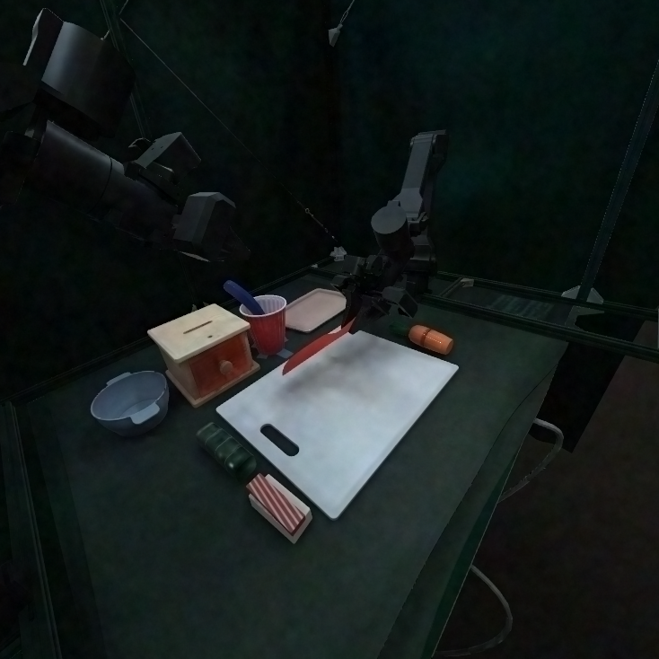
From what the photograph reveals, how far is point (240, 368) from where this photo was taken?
590 mm

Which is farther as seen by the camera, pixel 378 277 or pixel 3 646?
pixel 378 277

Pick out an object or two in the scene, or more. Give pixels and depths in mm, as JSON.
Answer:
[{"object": "wooden box", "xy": [199, 365], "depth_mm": 519}, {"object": "light blue pot", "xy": [119, 401], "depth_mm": 531}, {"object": "red cup", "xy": [272, 325], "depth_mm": 621}, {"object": "white cutting board", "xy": [366, 400], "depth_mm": 529}, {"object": "orange toy carrot", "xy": [438, 346], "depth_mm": 624}]

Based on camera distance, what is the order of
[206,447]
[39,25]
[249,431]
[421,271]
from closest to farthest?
[39,25], [206,447], [249,431], [421,271]

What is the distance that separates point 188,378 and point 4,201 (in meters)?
0.363

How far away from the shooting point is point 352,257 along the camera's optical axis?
0.528 m

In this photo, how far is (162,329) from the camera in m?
0.567

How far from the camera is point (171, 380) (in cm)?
60.6

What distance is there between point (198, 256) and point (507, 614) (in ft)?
1.630

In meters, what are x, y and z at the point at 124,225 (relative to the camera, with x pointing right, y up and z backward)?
(-0.199, 0.099, -0.274)

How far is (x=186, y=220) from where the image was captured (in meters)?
0.269

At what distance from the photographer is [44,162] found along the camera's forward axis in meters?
0.208

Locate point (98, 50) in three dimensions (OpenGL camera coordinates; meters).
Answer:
(-0.181, 0.216, -0.215)

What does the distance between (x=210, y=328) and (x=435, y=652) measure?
657 millimetres

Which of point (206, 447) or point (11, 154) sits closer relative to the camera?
point (11, 154)

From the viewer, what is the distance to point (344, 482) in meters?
0.405

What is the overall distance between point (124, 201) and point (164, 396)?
1.146 feet

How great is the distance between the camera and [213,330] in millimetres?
553
